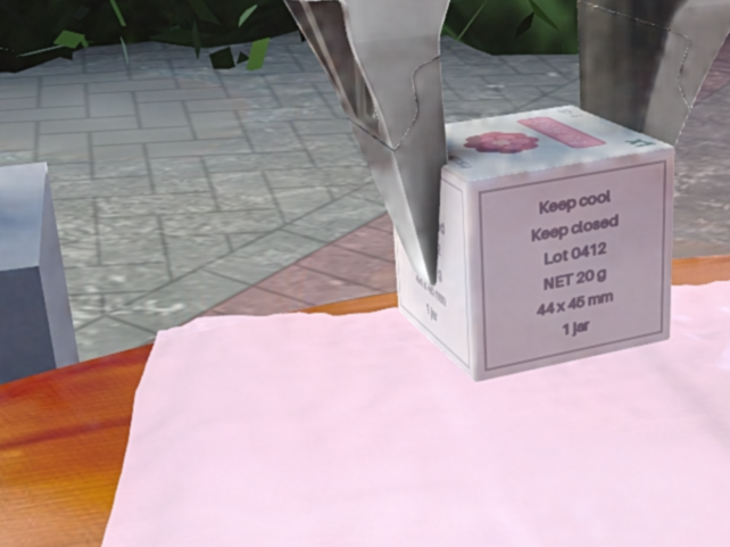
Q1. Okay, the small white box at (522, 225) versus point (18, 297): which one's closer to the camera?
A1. The small white box at (522, 225).

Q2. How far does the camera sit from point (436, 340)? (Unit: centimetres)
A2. 26.7 cm.

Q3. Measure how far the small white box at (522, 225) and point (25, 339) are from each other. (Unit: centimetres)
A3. 23.8 cm.

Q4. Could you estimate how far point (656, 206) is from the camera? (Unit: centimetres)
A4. 25.1 cm.

